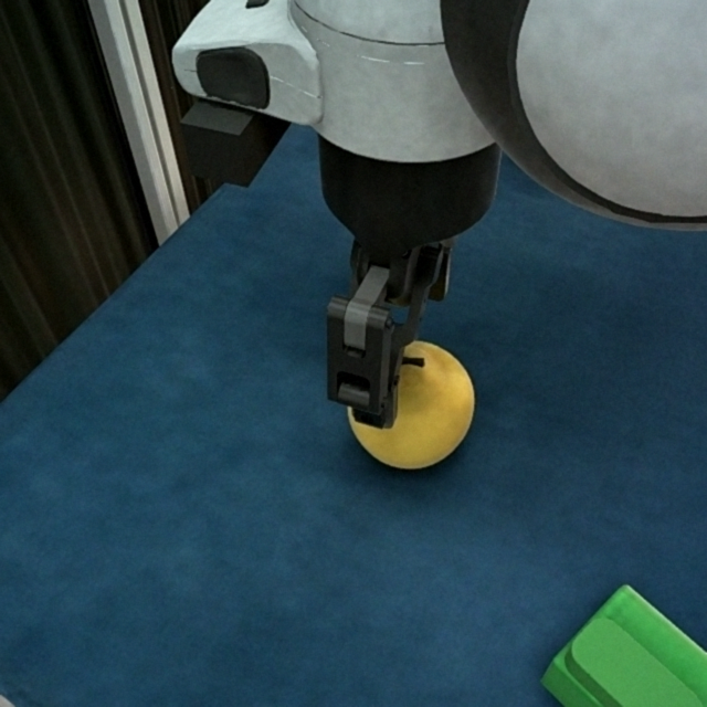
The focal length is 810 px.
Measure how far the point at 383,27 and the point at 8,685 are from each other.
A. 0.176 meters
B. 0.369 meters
B

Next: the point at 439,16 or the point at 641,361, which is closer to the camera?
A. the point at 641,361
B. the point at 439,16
B

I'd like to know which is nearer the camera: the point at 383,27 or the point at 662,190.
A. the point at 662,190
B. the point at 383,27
A

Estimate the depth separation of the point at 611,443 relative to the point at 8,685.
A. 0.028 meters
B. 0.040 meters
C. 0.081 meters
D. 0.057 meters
C

